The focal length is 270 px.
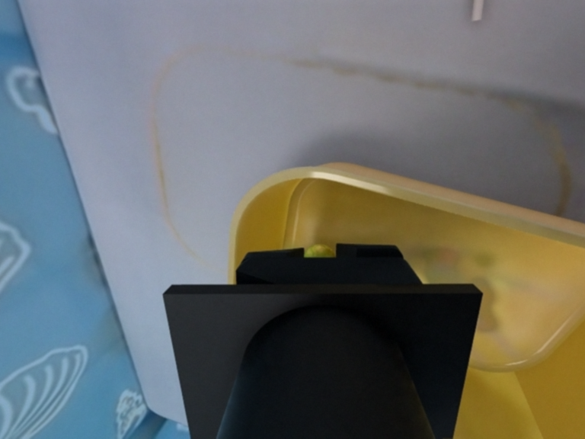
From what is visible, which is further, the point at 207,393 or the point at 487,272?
the point at 487,272

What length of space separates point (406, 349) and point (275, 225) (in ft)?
0.393

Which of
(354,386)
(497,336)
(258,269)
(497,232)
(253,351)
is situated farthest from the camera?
(497,336)

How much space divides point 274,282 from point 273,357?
0.033 meters

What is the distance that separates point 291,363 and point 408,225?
143mm

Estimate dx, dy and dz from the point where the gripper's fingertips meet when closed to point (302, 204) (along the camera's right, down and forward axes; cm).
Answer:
(-1.3, -3.6, 0.9)

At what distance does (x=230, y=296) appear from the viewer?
0.088 m

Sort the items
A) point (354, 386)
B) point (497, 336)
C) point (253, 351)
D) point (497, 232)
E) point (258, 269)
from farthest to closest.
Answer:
point (497, 336) > point (497, 232) > point (258, 269) > point (253, 351) > point (354, 386)

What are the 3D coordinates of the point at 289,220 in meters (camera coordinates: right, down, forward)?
(-0.001, 0.001, 0.207)

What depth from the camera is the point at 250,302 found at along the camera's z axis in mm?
88

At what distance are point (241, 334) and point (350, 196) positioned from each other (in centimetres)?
12.2

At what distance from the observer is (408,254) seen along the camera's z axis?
18.9 centimetres

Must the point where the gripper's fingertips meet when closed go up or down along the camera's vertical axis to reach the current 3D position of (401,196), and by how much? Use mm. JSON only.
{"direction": "up", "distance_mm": 35}

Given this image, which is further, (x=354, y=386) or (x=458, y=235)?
(x=458, y=235)

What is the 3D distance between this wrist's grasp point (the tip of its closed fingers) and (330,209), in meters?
0.034

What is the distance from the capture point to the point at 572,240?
0.306 feet

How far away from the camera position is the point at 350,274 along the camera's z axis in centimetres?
10.0

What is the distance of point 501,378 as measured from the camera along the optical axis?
19.7 cm

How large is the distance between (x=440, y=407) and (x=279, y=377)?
2.91 inches

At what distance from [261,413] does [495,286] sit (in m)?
0.193

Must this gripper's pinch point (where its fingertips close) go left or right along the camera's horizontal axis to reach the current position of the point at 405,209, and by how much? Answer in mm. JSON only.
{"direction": "right", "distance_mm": 57}

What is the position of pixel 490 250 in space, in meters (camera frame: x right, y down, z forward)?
(0.133, 0.021, 0.168)

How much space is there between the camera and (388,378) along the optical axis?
0.063 m

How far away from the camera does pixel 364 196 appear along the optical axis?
0.181 meters

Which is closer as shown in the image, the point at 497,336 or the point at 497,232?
the point at 497,232

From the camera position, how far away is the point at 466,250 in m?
0.173

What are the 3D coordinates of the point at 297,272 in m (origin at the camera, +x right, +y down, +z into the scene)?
(0.002, 0.021, 0.105)
